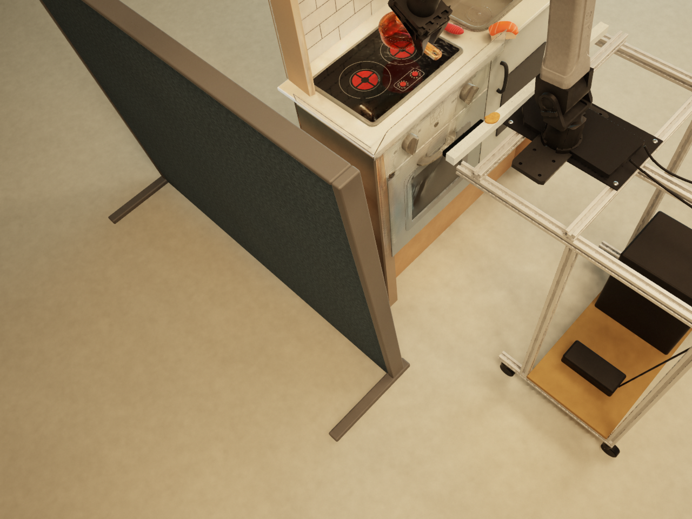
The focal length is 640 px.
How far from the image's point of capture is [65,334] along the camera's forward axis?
186.4cm

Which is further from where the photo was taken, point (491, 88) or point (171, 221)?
point (171, 221)

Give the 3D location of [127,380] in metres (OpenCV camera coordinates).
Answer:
(-0.606, 0.336, 1.769)

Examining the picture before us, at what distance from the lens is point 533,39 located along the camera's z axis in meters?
1.452

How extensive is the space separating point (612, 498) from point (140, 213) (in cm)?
157.7

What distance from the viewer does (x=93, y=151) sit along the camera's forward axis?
222.7 centimetres

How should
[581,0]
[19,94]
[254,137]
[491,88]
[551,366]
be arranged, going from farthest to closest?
[19,94]
[551,366]
[491,88]
[254,137]
[581,0]

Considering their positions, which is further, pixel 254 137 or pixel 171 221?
pixel 171 221

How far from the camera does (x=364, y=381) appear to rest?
1698mm

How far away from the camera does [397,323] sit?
1.775 meters

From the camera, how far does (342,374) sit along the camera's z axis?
171.4 centimetres

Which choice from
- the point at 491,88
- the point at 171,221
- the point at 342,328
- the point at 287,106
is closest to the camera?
the point at 491,88

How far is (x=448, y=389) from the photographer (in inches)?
65.51

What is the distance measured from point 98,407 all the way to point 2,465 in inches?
10.88

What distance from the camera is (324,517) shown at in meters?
1.534

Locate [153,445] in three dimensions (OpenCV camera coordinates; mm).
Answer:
(-502, 485, 1668)

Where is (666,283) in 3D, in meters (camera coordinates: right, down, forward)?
(0.692, 0.051, 1.378)

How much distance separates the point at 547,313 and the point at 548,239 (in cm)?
63.0

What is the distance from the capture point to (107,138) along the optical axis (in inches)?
88.63

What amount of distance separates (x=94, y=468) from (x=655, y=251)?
4.818ft

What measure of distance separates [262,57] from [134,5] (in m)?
0.670

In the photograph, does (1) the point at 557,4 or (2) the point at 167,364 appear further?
(2) the point at 167,364

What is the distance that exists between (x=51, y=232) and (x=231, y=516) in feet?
3.614
